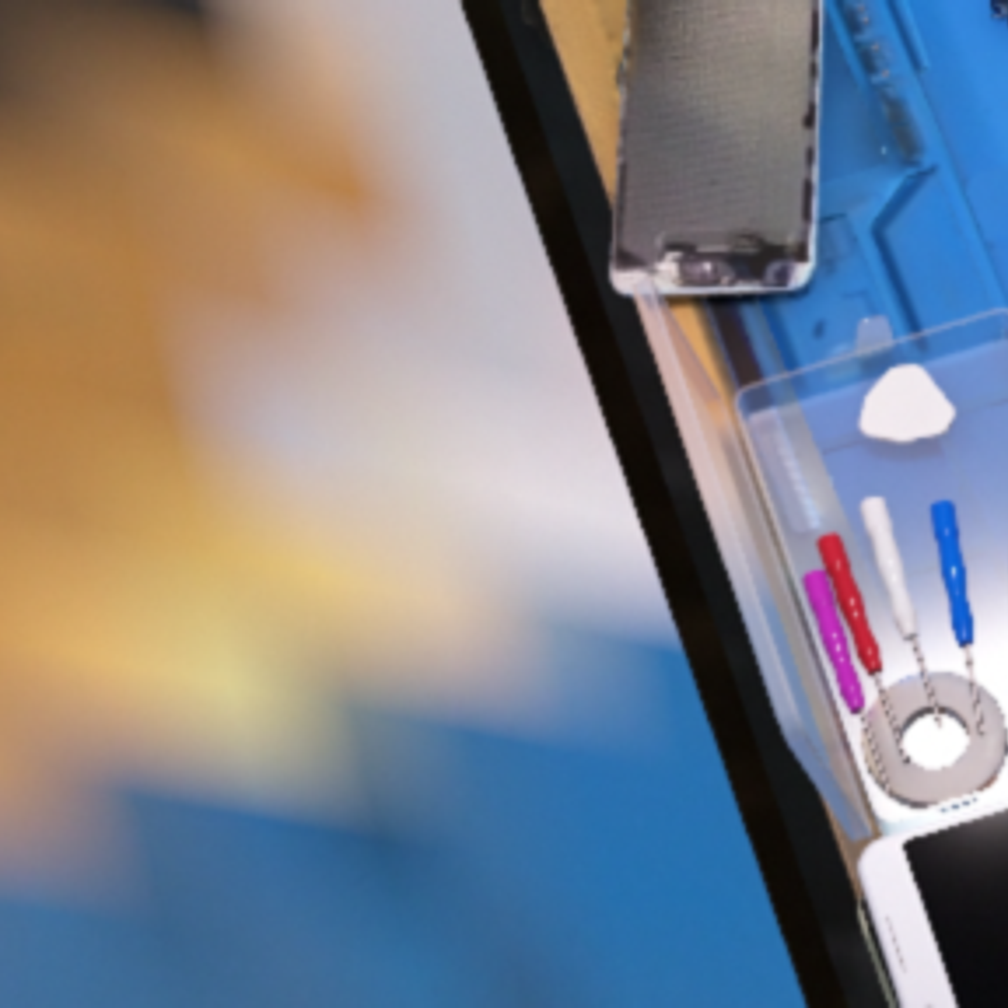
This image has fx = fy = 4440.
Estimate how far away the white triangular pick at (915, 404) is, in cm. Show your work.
Physical span ≈ 3.0 cm
Endpoints: (864, 404), (952, 404)
Span in the image = 952 − 864 = 88 px
Depth = focal length × physical span / span in the image = 4440 × 3.0 / 88 = 151.4 cm
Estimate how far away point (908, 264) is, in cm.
156.3
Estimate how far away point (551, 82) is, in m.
2.12
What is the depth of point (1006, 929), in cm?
139.8
